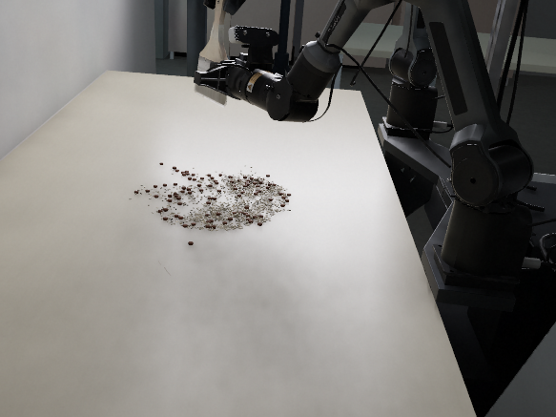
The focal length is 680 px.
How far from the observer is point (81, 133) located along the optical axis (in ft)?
4.47

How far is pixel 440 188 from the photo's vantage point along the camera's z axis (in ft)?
3.88

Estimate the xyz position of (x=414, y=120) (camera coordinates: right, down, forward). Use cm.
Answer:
(27.7, -17.8, 138.5)

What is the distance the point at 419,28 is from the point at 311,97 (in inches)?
17.41

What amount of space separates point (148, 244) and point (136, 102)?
28.54 inches

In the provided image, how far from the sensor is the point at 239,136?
4.628 feet

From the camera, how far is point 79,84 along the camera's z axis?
1621 mm

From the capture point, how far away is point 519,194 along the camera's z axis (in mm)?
1228

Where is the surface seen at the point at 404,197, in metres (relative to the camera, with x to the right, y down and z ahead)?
(0.246, -0.022, 1.320)

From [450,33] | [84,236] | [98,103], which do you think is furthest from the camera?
[98,103]

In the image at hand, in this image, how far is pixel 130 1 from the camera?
2.06 meters

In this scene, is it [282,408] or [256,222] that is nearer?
[282,408]

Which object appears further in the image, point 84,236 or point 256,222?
point 256,222

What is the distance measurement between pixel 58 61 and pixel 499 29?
91.7cm

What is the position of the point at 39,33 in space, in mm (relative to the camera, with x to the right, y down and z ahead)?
(-472, -345, 1337)

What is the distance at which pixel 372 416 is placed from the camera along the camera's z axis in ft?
2.16

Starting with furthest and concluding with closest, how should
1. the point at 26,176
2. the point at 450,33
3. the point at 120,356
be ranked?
the point at 26,176 > the point at 450,33 > the point at 120,356

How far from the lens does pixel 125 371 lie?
2.267 ft

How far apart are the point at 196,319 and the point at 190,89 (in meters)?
1.05

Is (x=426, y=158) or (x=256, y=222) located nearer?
(x=256, y=222)

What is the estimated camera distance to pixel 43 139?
4.297 ft

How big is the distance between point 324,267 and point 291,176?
33.7 centimetres

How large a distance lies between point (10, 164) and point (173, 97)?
1.803ft
